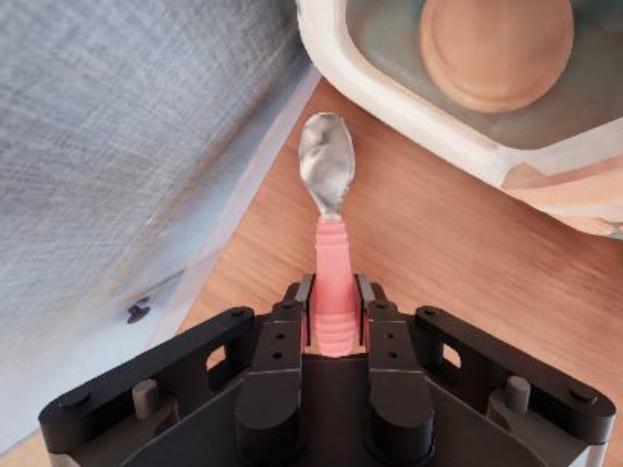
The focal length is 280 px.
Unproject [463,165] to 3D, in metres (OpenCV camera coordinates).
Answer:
(0.098, -0.043, 0.168)

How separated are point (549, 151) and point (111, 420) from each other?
190 mm

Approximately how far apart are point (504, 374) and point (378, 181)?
135 mm

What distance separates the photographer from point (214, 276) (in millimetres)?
193

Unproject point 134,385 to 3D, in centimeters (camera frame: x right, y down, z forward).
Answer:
(-4.3, 3.8, 7.4)

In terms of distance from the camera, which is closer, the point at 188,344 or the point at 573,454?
the point at 573,454

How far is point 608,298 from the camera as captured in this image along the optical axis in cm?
17.1

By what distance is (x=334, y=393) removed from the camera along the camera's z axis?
2.64 inches

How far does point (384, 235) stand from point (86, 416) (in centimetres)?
15.8

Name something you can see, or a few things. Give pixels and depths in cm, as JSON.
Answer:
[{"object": "spoon", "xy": [322, 165], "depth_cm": 15.9}]

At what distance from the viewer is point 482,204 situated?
177mm

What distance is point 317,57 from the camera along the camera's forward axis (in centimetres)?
15.9

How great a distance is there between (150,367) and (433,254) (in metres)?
0.16

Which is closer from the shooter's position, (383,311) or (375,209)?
(383,311)

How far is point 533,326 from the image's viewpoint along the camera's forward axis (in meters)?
0.17

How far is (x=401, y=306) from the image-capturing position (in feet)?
0.60

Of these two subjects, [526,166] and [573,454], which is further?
[526,166]

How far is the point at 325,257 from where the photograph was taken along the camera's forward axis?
145mm
